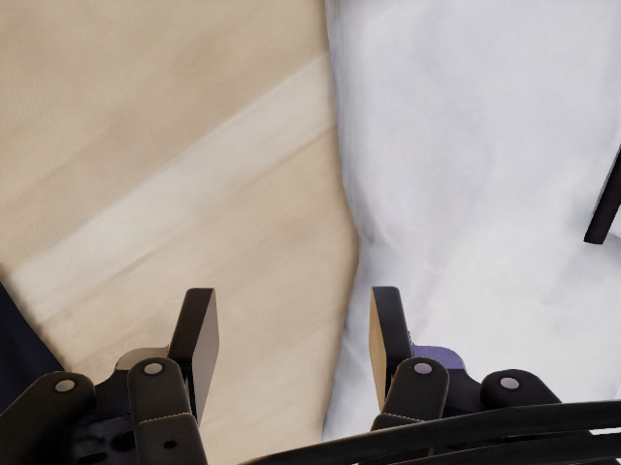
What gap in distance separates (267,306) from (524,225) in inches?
4.71

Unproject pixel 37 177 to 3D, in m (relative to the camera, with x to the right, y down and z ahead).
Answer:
(-0.115, -0.023, 0.290)

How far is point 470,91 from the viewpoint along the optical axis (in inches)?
10.44

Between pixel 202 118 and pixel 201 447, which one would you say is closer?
pixel 201 447

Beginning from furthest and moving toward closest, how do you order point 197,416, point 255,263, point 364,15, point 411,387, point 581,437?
point 255,263, point 364,15, point 197,416, point 411,387, point 581,437

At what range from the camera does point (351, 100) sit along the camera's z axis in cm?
26.9

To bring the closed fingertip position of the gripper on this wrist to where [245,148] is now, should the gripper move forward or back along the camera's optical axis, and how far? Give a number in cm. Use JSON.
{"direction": "forward", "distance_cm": 8.1}

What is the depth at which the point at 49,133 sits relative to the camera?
281 millimetres

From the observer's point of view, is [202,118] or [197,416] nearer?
[197,416]

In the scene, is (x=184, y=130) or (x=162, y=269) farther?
(x=162, y=269)

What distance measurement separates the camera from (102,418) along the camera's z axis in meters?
0.150

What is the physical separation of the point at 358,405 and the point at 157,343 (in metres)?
0.101

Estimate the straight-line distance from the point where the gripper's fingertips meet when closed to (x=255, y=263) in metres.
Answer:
0.106

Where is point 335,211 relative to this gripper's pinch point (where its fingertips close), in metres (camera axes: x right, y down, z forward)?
(0.016, -0.032, 0.093)

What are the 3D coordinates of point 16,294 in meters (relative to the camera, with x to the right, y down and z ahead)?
(-0.134, 0.029, 0.315)

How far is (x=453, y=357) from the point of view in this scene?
0.168 m

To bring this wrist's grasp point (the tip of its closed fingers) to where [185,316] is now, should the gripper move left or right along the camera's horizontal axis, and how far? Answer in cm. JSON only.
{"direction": "left", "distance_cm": 2.8}

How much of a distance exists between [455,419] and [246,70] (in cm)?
19.4

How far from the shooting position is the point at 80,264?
1.010ft

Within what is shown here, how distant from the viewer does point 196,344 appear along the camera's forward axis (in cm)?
16.9

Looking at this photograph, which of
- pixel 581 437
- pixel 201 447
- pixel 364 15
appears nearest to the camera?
pixel 581 437

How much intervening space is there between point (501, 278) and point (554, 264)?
0.077 feet

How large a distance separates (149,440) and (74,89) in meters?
0.185

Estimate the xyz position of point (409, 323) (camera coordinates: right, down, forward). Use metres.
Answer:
(0.045, 0.041, 0.312)

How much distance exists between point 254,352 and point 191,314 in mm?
152

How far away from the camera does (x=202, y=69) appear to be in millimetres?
270

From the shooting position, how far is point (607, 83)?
0.870 feet
